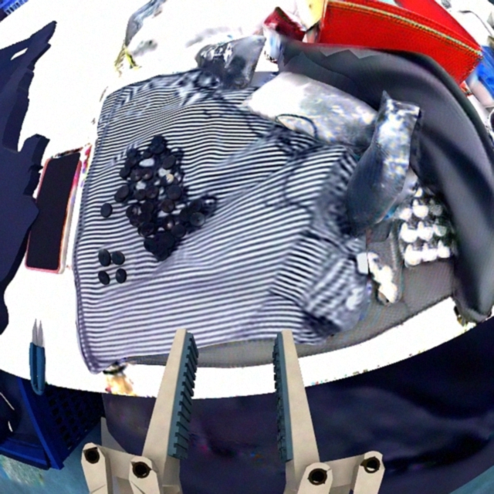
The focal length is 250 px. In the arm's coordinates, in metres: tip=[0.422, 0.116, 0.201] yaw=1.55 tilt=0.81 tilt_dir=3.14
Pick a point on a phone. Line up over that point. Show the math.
Phone: at (45, 238)
Where the gripper would land: (242, 319)
Error right in the image ≈ -0.240 m
Error up in the image ≈ 0.076 m
Image right, in the arm's axes = (cos(yaw), sin(yaw)) = (cos(1.55), sin(1.55)) = (0.021, 1.000)
Image up, in the arm's axes = (-sin(yaw), cos(yaw)) = (-1.000, 0.021)
Move = error right × image right + error up × image up = -0.240 × (0.021, 1.000) + 0.076 × (-1.000, 0.021) = (-0.081, -0.238) m
New position = tip + move = (0.422, 0.116) + (-0.081, -0.238) = (0.341, -0.122) m
Length of the move = √((-0.081)² + (-0.238)²) = 0.251 m
Lined up already (within 0.02 m)? 0.251 ≥ 0.02, so no
